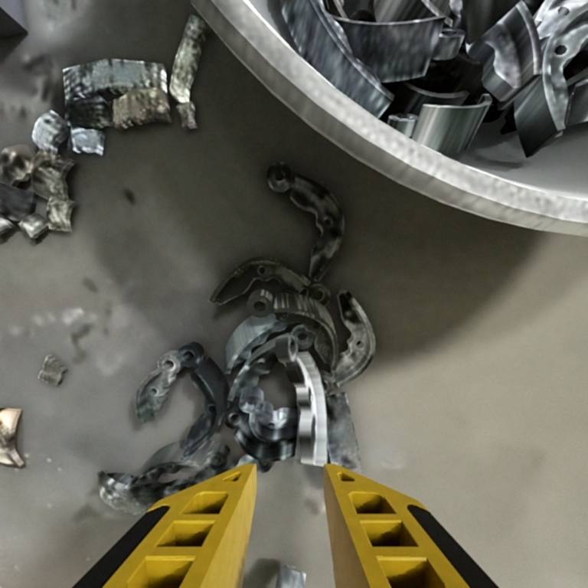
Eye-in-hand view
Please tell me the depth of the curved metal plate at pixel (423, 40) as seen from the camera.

11.0 cm.

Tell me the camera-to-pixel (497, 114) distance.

13.9 cm.

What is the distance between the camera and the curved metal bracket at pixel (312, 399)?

15.3 cm.

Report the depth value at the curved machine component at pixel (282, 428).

16.2 cm.

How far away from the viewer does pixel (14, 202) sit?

15.8 cm.

